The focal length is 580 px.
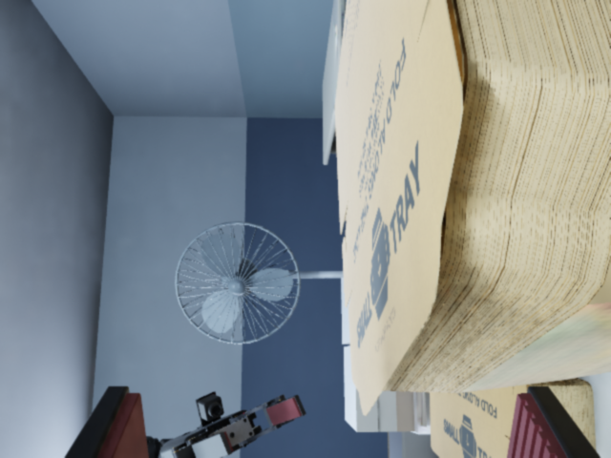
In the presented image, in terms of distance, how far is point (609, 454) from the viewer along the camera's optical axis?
1.098 feet

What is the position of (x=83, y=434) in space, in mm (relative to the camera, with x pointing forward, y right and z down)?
(117, -45, 41)

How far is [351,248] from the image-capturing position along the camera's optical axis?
0.292 m

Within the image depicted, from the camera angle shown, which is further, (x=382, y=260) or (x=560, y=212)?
(x=382, y=260)

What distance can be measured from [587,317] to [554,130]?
0.058m

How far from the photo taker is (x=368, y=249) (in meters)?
0.234

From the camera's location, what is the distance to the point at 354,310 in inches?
10.96

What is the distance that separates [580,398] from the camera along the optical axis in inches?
13.85

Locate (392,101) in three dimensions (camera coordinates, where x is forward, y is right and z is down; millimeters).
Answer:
(181, 27, -40)

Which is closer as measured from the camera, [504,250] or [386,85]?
[504,250]

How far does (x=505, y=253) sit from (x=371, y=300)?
94mm

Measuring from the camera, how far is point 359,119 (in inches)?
10.39

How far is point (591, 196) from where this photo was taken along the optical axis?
12.7 cm

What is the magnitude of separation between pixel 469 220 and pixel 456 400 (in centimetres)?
40.6

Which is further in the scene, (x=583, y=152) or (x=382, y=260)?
(x=382, y=260)

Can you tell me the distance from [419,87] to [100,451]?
4.28 inches

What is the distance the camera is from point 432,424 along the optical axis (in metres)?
0.585
